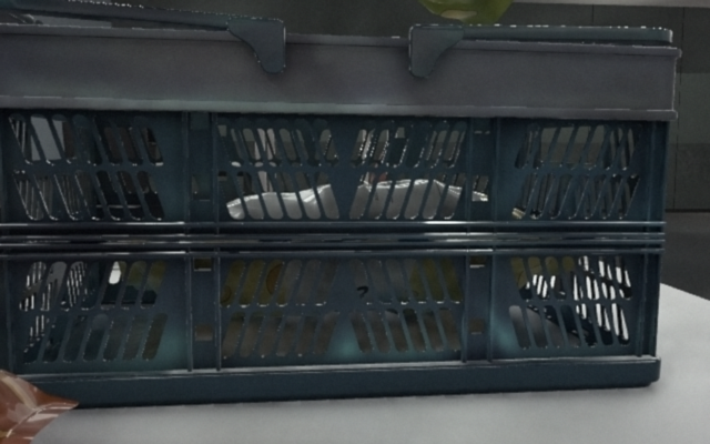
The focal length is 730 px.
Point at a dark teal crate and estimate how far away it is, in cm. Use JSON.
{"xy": [133, 342], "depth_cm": 39.3}
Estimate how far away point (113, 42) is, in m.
0.289
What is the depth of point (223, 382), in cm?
30.8
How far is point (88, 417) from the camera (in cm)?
29.7
